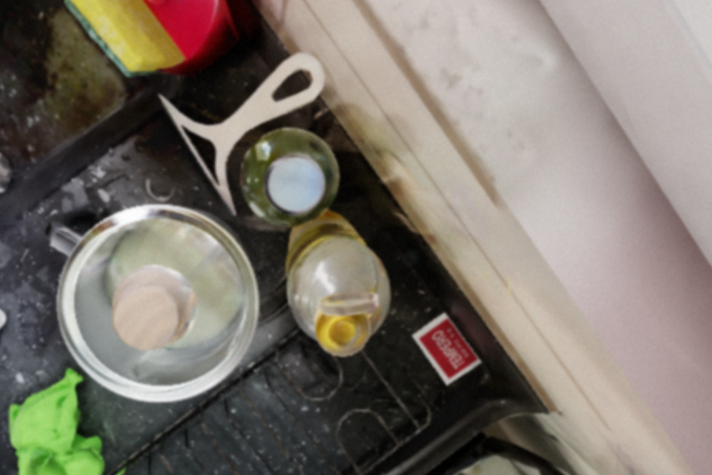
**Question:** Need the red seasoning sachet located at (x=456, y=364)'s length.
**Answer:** 3.0 inches

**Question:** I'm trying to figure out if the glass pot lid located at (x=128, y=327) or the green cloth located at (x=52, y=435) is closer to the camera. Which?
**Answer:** the glass pot lid

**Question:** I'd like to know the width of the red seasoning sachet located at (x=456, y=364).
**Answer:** 1.9 inches

